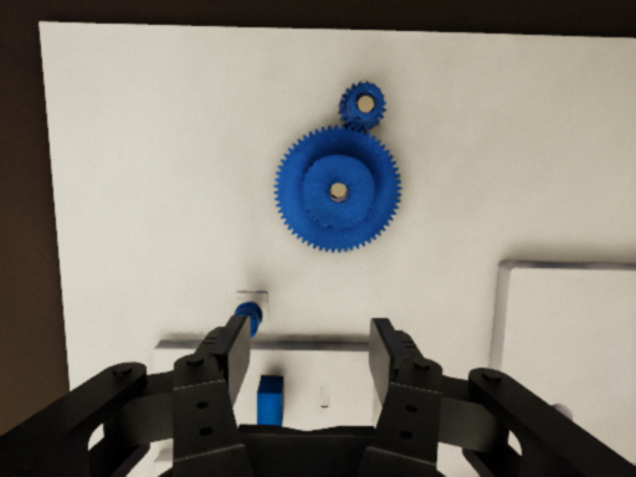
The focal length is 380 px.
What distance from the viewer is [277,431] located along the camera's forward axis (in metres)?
0.084

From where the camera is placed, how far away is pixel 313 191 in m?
0.171

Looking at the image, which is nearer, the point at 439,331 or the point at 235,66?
the point at 235,66

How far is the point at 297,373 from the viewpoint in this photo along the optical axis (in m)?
0.197

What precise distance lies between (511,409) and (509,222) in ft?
0.415

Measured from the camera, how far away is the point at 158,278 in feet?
0.649

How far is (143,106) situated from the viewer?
184 millimetres

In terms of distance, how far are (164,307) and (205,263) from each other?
3.3cm

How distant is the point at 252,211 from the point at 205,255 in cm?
3.4

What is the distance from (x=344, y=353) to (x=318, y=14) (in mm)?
171

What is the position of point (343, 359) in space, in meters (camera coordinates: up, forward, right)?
(-0.063, 0.196, 0.013)

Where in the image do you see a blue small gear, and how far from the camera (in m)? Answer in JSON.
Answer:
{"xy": [349, 116], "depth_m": 0.176}

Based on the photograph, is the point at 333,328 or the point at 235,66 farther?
the point at 333,328

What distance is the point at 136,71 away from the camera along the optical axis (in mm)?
182

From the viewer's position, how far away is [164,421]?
104mm

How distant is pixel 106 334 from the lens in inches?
7.97

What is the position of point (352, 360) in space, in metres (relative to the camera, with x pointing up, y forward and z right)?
(-0.064, 0.197, 0.018)

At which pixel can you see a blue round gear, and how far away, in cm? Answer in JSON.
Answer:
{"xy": [372, 168], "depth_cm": 18.0}
